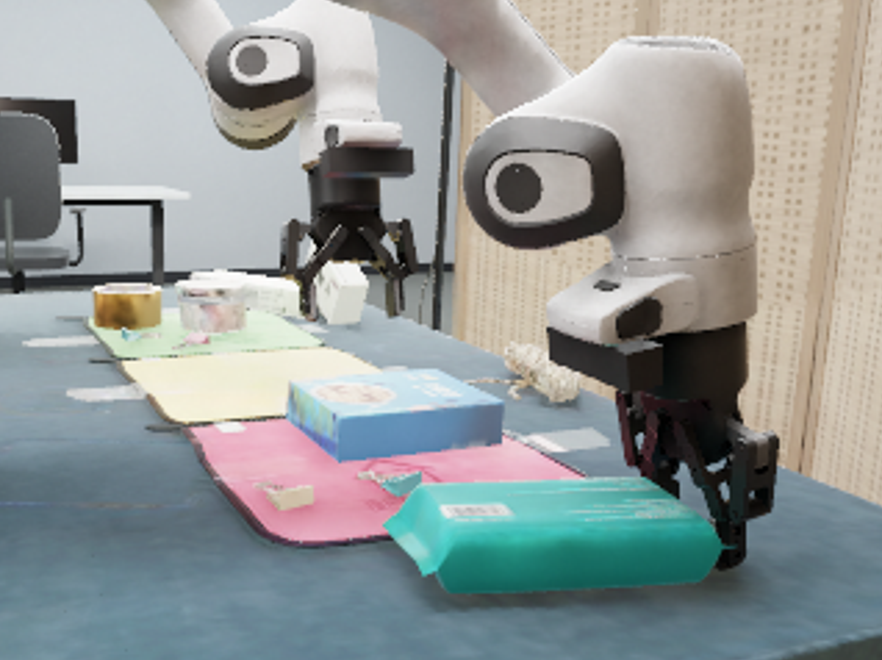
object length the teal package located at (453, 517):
20.3 cm
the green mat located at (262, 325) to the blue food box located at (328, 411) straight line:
60.1 cm
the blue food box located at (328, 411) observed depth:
84.2 cm
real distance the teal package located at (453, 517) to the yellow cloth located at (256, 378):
54.3 cm
